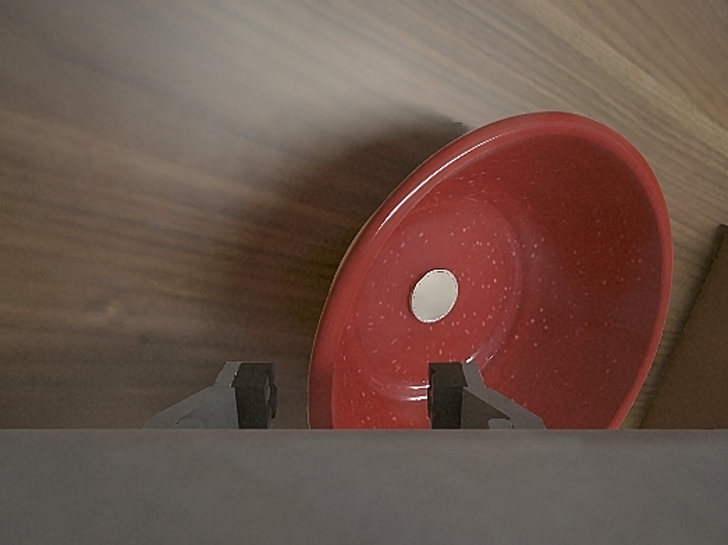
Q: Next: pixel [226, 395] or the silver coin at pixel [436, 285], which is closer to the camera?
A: It looks like pixel [226, 395] is nearer.
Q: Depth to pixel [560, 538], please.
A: Roughly 9.4 cm.
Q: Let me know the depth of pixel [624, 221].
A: It's 22.3 cm away.
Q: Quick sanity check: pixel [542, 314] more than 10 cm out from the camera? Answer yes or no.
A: Yes.
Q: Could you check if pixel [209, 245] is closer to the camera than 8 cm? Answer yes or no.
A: No.
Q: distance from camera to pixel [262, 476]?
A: 10.9 cm, roughly.
